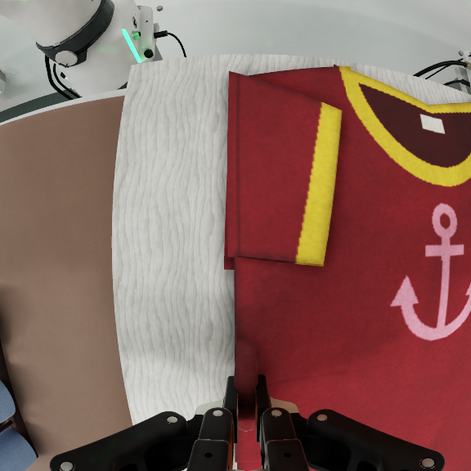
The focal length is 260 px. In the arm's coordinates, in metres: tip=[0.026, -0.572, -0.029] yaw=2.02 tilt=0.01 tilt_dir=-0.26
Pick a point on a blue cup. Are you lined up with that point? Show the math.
Blue cup: pixel (2, 409)
Where the gripper would land: (246, 375)
Error right in the picture ≈ -0.355 m
Error up in the picture ≈ -0.164 m
Picture right, in the arm's axes = (cos(yaw), sin(yaw)) = (cos(2.02), sin(2.02)) = (-0.434, 0.901)
Picture up, in the arm's axes = (-sin(yaw), cos(yaw)) = (-0.901, -0.434)
Move = error right × picture right + error up × picture up = -0.355 × (-0.434, 0.901) + (-0.164) × (-0.901, -0.434) = (0.302, -0.249) m
Target = tip + move = (0.026, -0.572) + (0.302, -0.249) = (0.328, -0.821) m
Distance to move = √(0.302² + (-0.249)²) = 0.391 m
Lined up (within 0.02 m)? 0.391 ≥ 0.02, so no
